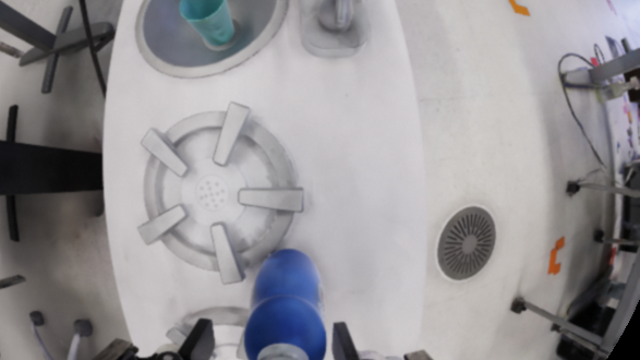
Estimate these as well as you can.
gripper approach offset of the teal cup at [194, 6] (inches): 4
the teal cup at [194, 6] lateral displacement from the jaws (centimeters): left by 9
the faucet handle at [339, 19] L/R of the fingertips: right
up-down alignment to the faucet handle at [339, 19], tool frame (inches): up by 8
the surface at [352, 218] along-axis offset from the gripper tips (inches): 3
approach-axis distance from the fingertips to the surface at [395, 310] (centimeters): 7
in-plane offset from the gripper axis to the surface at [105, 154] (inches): left by 7; up by 4
